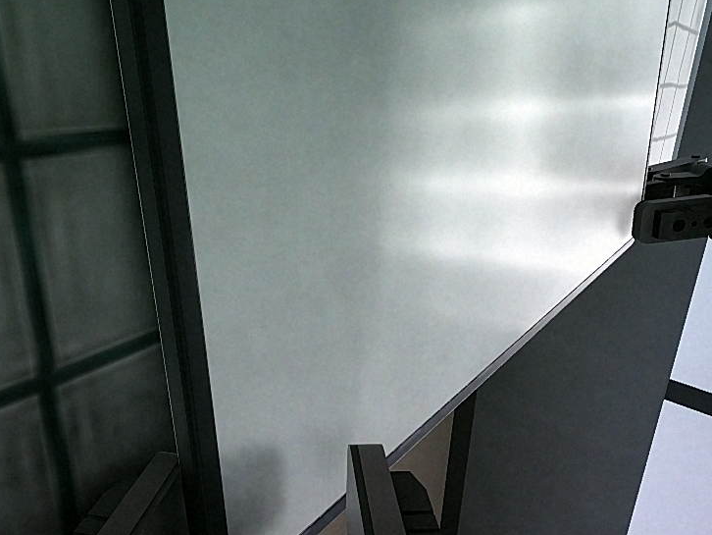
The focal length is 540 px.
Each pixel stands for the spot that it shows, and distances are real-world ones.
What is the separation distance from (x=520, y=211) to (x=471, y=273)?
0.113ft

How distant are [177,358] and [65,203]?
0.098 feet

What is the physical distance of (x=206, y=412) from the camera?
0.295ft

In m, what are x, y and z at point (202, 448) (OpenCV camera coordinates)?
(-0.026, 0.031, 0.091)

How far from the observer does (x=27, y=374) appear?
0.081 metres

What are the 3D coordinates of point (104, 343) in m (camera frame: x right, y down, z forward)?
(-0.044, 0.013, 0.091)

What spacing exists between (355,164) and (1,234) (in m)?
0.065

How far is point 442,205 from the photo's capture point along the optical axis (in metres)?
0.140

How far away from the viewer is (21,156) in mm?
73

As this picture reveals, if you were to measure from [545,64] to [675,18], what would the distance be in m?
0.265

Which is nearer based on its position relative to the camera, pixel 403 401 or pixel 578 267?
pixel 403 401

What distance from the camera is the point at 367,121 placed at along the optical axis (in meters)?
0.109

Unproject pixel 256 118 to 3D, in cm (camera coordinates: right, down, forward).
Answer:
(-1.6, -2.5, 8.6)

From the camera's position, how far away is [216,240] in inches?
3.33

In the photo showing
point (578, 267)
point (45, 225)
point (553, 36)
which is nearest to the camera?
point (45, 225)

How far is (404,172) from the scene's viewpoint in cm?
12.3

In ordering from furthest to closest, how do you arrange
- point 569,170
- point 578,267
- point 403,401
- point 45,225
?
point 578,267, point 569,170, point 403,401, point 45,225

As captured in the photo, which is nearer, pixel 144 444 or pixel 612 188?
pixel 144 444

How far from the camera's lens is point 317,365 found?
112 millimetres

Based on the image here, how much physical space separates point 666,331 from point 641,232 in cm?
167.4

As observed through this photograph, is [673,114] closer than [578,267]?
No

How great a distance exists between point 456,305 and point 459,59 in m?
0.067

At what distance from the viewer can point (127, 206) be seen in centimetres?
8.8
